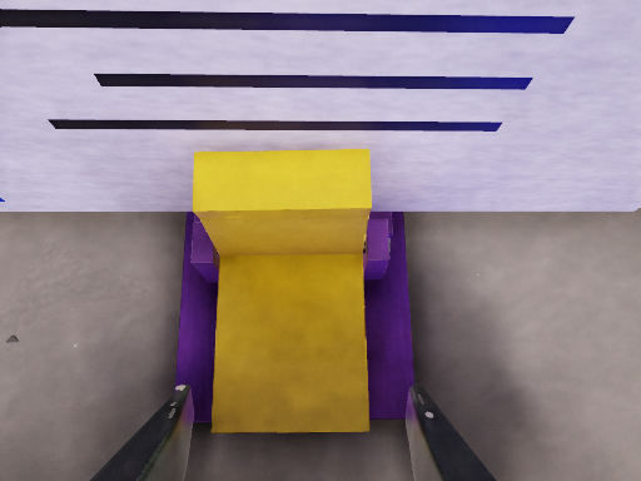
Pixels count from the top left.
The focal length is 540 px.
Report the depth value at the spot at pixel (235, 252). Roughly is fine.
15 cm
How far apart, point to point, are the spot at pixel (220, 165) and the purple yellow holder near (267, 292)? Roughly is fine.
4 cm
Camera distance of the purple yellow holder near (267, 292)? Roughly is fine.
15 cm
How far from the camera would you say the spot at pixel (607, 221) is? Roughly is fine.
18 cm
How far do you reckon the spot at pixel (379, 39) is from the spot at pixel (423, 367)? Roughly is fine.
11 cm
